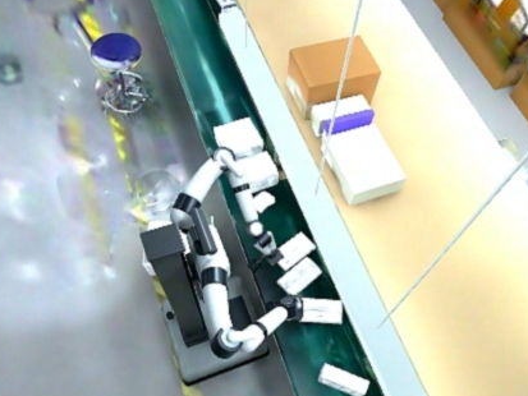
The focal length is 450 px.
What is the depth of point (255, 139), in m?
2.168
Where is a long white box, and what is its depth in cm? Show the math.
Position in the image: (382, 174)
Edges: (346, 131), (380, 196)
Apparent size = sqrt((380 - 346)^2 + (196 - 131)^2) = 73 px
True size: about 27.0 cm
Depth = focal length * true size / apparent size = 450 * 27.0 / 73 = 166.4 cm
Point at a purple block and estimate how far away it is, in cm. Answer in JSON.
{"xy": [350, 120], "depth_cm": 163.5}
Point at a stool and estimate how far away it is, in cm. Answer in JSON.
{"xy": [119, 67], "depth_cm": 278.0}
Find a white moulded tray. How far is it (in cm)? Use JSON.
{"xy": [327, 307], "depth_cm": 194.0}
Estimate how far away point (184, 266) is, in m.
1.629
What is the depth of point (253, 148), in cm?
221.2
